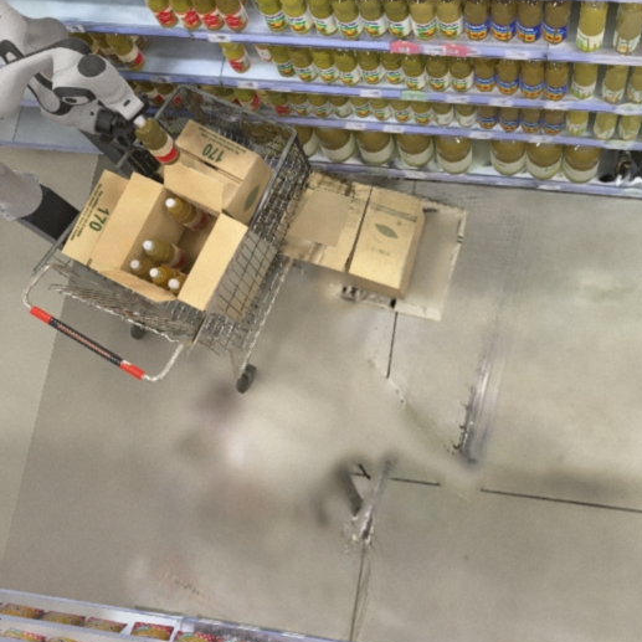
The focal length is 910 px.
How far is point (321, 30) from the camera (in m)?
3.023
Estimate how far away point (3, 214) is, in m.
3.219
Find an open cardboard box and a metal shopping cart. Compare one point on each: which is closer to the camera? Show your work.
Open cardboard box: at (216, 237), depth ~ 300.5 cm
Metal shopping cart: at (246, 376), depth ~ 381.0 cm
Compare the depths: 300.5 < 381.0
Answer: open cardboard box
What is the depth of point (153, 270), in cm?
303.4
